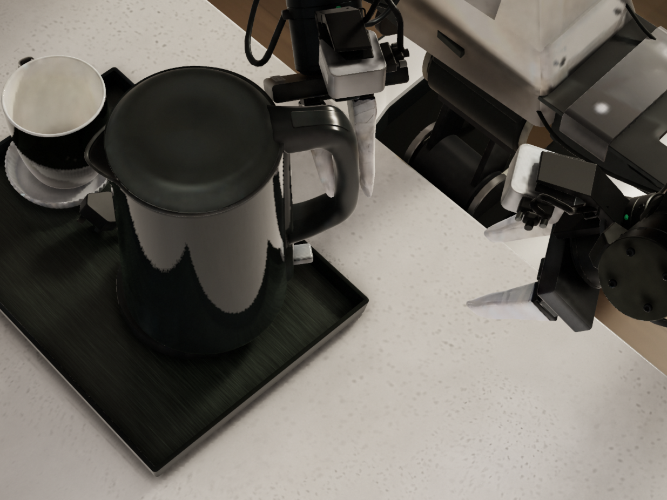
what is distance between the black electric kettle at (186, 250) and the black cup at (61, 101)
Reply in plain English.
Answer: That's roughly 1.1 ft.
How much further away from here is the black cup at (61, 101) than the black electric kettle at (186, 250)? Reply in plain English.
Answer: It's 0.8 ft farther away.
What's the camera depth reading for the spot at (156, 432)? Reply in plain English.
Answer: Close to 4.1 ft.
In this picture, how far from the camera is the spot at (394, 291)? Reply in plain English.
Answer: I'd estimate 4.4 ft.
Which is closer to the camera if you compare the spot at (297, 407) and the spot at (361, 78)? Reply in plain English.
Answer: That would be the spot at (361, 78).
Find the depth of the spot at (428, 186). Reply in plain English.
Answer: The spot at (428, 186) sits about 4.6 ft away.
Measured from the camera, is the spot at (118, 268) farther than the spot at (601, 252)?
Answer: yes
